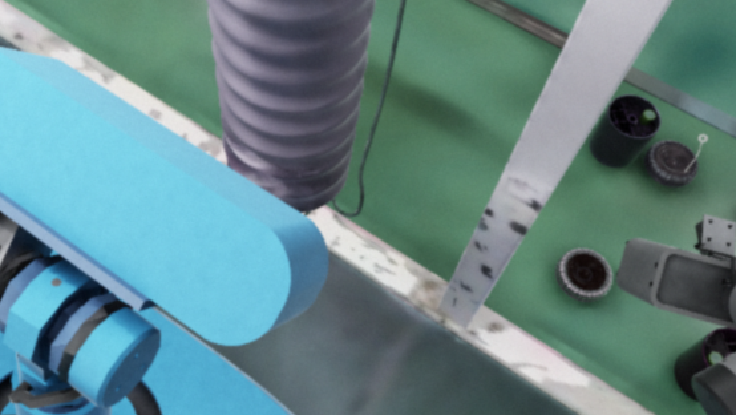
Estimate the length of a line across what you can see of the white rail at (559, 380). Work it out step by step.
Physical size ≈ 4.5 cm
Opposite edges: (550, 396), (572, 361)
Size in the image = √((572 - 550)² + (396 - 361)²) = 41 px
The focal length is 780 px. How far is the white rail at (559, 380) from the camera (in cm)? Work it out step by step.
Distance from the camera = focal length · physical size / size in the image = 780 · 4.5 / 41 = 85.6 cm
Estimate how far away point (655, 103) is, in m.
1.021
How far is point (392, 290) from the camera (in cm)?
86.2
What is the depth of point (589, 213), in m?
0.940
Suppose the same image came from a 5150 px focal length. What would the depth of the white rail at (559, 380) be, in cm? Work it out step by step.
Distance from the camera = focal length · physical size / size in the image = 5150 · 4.5 / 41 = 565.2 cm
